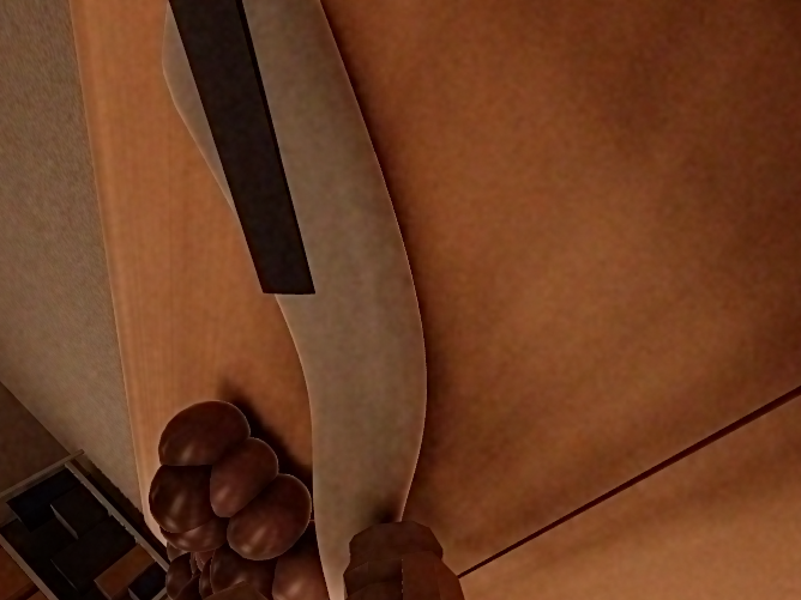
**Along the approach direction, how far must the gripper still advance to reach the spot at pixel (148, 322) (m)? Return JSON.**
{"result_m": 0.051}

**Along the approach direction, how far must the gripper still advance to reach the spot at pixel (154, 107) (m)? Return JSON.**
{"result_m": 0.016}

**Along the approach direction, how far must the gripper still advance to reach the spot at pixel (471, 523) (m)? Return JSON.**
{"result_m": 0.010}

